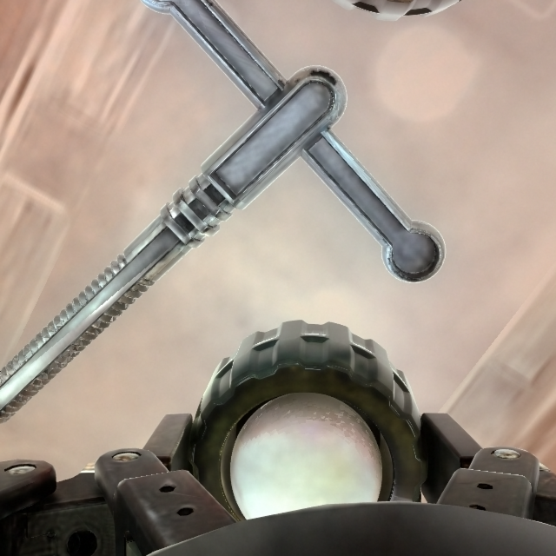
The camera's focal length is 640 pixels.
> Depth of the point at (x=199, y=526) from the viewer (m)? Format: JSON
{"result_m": 0.084}
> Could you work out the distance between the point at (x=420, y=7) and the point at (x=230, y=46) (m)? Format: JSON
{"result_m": 0.049}
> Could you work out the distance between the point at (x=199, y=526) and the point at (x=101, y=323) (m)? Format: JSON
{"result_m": 0.118}
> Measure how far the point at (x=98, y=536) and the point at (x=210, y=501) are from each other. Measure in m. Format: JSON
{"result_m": 0.038}
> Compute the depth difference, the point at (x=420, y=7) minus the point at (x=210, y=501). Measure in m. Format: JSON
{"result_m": 0.060}
